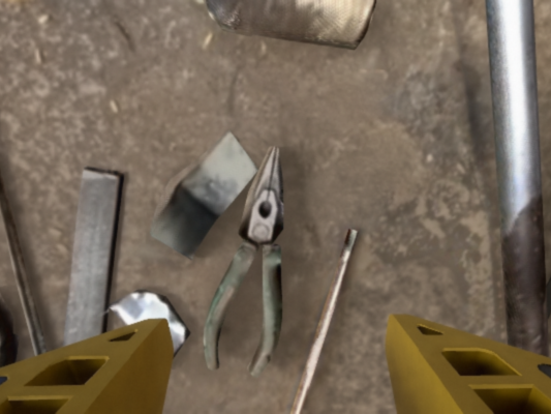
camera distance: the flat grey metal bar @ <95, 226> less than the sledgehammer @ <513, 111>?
No.
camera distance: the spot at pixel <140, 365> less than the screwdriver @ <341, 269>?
Yes.
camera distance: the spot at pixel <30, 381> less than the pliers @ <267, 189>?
Yes.
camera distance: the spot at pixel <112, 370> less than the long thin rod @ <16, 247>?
Yes.
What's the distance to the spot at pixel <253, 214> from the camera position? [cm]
23.0
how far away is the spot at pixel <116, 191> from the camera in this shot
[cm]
24.4
